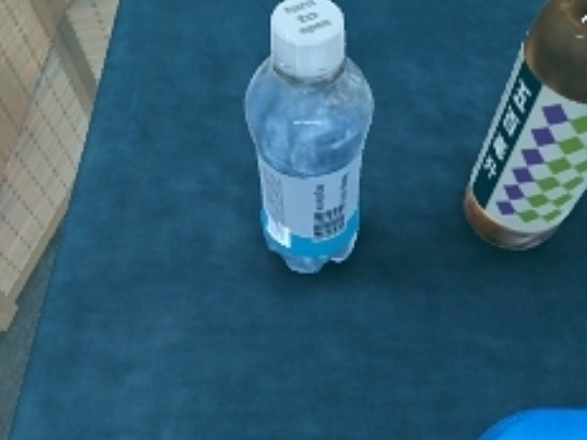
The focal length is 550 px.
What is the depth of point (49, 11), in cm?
108.2
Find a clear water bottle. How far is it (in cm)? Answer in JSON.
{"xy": [299, 195], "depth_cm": 28.0}
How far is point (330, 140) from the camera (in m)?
0.24
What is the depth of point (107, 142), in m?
0.40
